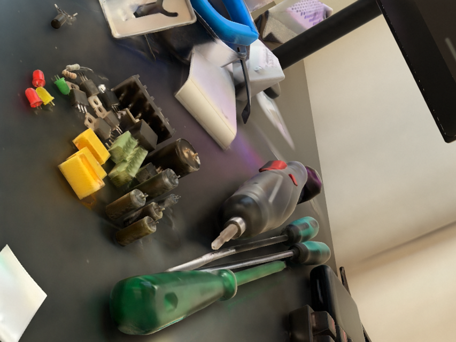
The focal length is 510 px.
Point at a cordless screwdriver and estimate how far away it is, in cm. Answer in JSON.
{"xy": [282, 192], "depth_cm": 39.6}
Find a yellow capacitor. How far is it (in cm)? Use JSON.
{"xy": [82, 185], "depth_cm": 24.3}
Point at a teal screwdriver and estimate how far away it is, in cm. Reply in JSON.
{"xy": [307, 257], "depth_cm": 46.3}
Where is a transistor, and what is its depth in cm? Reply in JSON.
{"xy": [82, 103], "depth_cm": 27.7}
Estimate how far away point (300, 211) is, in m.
0.58
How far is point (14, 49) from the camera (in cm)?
25.4
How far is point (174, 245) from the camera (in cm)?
30.5
